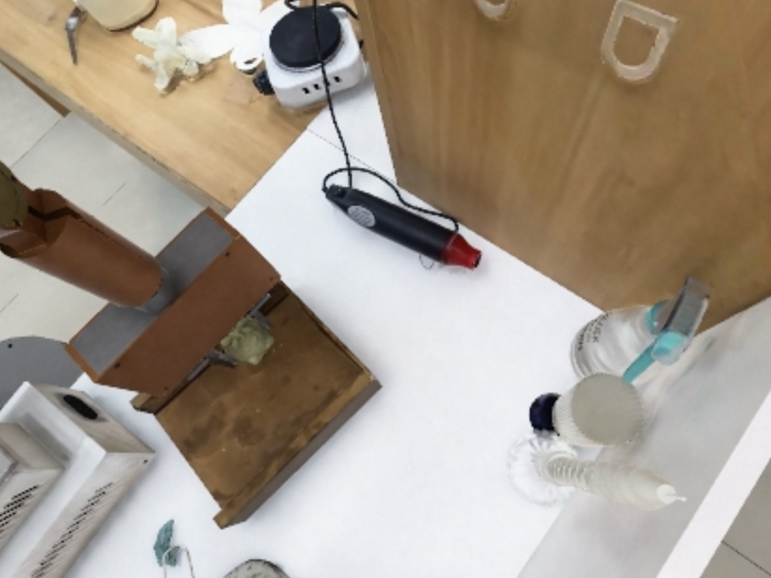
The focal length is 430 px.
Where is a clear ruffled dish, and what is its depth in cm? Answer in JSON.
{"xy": [541, 446], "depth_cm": 47.6}
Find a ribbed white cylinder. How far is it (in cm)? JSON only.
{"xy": [610, 410], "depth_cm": 40.0}
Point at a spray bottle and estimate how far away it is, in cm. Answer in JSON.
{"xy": [644, 330], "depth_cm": 38.2}
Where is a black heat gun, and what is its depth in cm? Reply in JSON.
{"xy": [451, 242], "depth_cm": 51.7}
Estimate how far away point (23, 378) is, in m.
1.10
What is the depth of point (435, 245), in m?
0.52
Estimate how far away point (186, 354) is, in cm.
38.0
